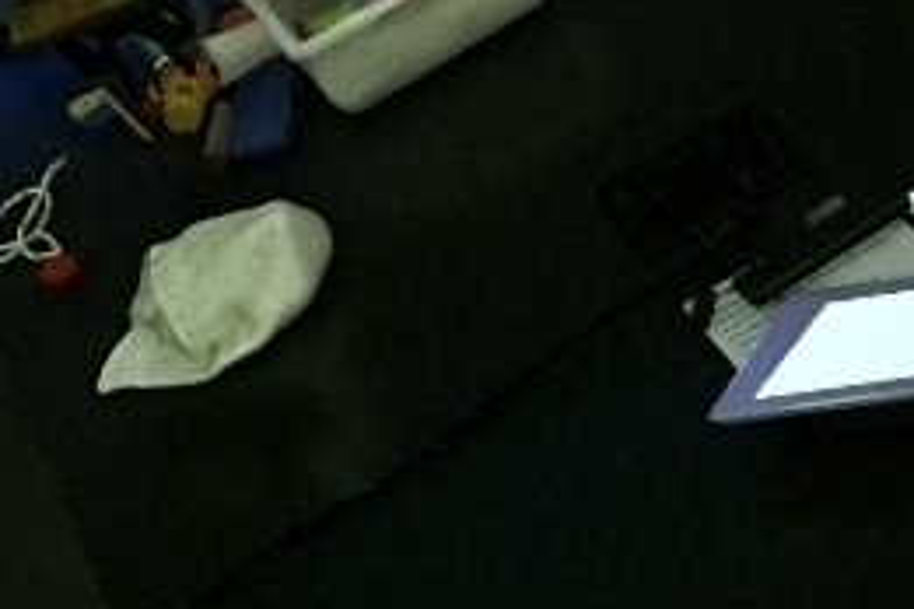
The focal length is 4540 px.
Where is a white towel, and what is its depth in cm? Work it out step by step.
Location: (183, 320)
Endpoints: (119, 344), (332, 238)
Size in pixels = √((332 - 119)² + (344 - 238)²) = 238 px
Physical size ≈ 21.7 cm
Depth = focal length · physical size / size in pixels = 4540 · 21.7 / 238 = 413.9 cm
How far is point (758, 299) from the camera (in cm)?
372.9
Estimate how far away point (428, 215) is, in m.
4.097
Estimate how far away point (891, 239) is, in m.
3.728
